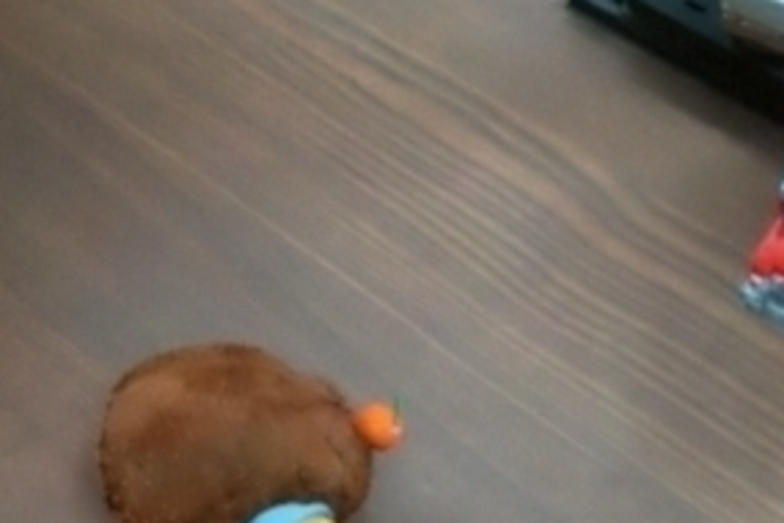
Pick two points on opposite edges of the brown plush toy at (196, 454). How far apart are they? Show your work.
Physical size ≈ 11.8 cm
Edge pixels: (96, 444), (371, 473)
Apparent size = √((371 - 96)² + (473 - 444)²) = 277 px
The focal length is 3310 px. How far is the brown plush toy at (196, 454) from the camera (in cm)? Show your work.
Distance from the camera = focal length × physical size / apparent size = 3310 × 11.8 / 277 = 141.0 cm
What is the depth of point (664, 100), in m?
1.703
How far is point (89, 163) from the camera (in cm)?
169.1
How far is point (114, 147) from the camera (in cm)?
170.2
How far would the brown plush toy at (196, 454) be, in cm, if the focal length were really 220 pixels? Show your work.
Distance from the camera = focal length × physical size / apparent size = 220 × 11.8 / 277 = 9.4 cm
